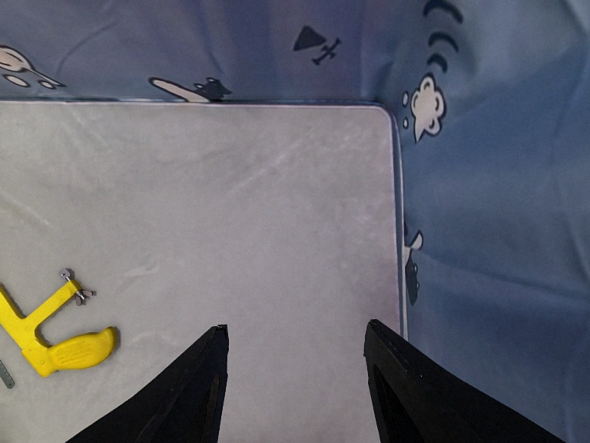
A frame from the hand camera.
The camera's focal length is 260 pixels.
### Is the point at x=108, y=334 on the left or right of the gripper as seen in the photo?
left

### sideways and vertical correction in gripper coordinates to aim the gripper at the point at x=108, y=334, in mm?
250 mm to the left, 206 mm down

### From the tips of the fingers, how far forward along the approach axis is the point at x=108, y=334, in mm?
207 mm

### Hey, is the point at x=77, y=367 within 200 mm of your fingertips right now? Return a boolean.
false

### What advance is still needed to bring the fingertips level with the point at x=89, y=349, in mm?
198 mm

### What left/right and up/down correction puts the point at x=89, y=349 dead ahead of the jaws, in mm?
275 mm to the left, 223 mm down

